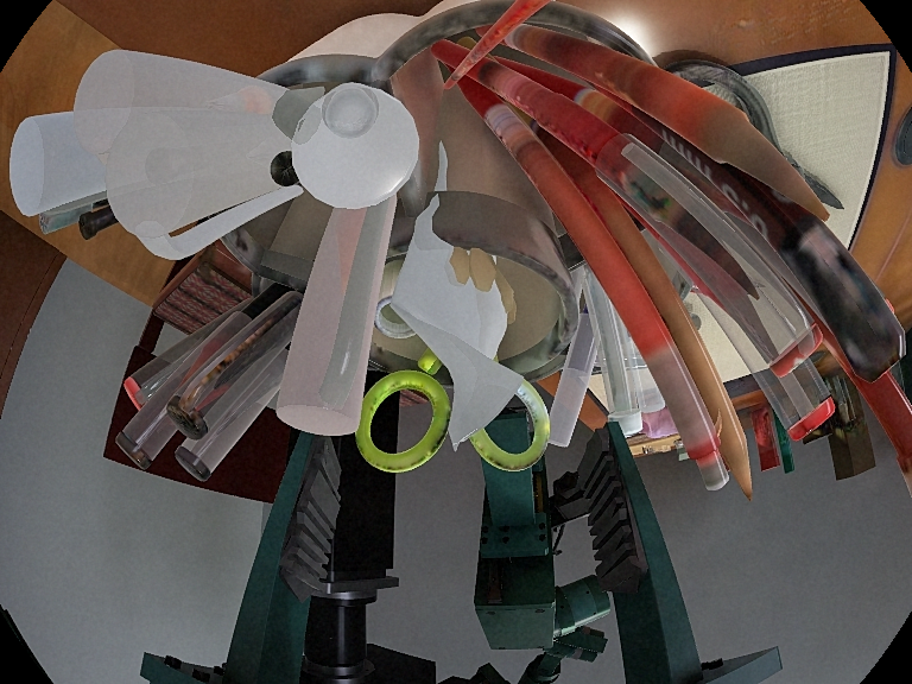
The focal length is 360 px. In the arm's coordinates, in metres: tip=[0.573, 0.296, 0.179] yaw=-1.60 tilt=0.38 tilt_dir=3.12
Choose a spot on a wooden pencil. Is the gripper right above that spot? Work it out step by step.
Wooden pencil: at (652, 266)
Going straight down, the gripper lands at: (459, 189)
Offset right in the picture ≈ 0.042 m
Offset up in the picture ≈ 0.052 m (measured in the arm's xy plane; from this camera angle, the point appears below the landing spot)
Picture right, in the arm's axes = (cos(yaw), sin(yaw)) = (cos(-1.60), sin(-1.60)) = (-0.029, -1.000)
Picture up, in the arm's axes = (-sin(yaw), cos(yaw)) = (1.000, -0.029)
Move = offset right × picture right + offset up × picture up = 0.042 × (-0.029, -1.000) + 0.052 × (1.000, -0.029) = (0.051, -0.044) m
New position = tip + move = (0.573, 0.296) + (0.051, -0.044) = (0.624, 0.252) m
Length of the move = √(0.051² + (-0.044)²) = 0.067 m
Lined up (within 0.02 m)? 0.067 ≥ 0.02, so no
